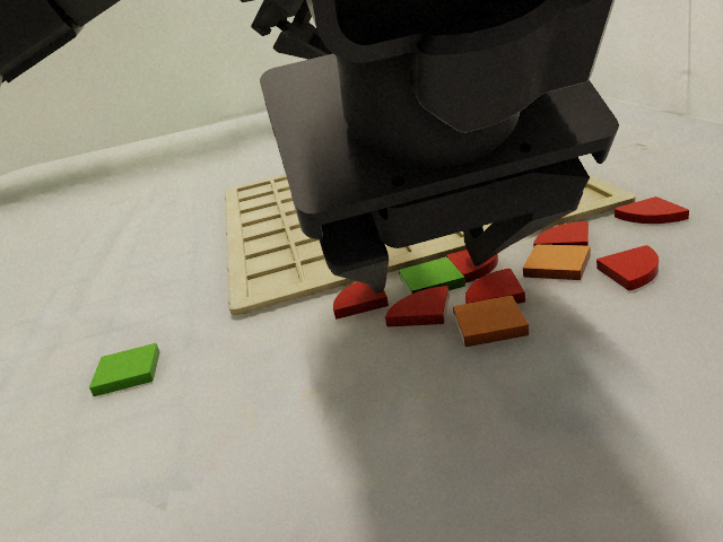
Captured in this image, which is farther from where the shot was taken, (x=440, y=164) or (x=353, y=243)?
(x=353, y=243)

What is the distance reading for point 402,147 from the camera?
0.593ft

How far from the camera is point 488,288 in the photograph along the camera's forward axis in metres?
0.265

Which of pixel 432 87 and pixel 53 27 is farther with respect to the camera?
pixel 53 27

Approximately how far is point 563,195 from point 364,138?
7.0 centimetres

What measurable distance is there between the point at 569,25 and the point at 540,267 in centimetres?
13.7

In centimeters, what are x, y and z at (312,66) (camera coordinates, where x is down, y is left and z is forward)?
(-7.0, 1.7, 21.3)

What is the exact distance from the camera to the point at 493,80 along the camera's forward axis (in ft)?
0.496

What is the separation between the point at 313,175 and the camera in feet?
0.614

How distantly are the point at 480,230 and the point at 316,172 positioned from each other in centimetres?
11.2

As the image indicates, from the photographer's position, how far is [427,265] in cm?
29.6

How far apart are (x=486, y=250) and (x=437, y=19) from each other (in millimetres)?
132

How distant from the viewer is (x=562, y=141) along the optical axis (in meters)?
0.188

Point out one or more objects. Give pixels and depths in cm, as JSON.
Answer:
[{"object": "orange square tile", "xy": [497, 326], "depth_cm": 23.7}, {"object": "red quarter circle tile", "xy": [486, 289], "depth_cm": 26.4}, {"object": "green tile", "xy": [450, 273], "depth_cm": 28.4}]

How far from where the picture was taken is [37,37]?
0.542 m

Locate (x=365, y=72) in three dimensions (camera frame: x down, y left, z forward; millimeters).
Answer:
(-52, -1, 165)

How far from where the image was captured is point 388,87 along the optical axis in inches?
6.46

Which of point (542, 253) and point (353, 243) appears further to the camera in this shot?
point (542, 253)
